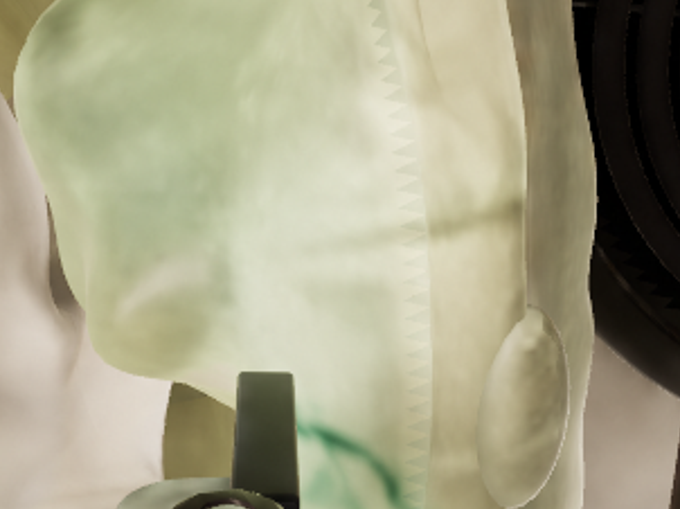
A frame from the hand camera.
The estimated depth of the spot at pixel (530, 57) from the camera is 19.0 cm.
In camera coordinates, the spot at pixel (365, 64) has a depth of 17.1 cm.
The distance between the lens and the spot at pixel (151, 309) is 19.5 cm.
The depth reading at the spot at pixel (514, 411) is 18.3 cm.
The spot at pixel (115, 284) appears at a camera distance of 19.7 cm.
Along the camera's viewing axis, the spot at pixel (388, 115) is 17.2 cm out.
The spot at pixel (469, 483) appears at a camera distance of 18.9 cm.
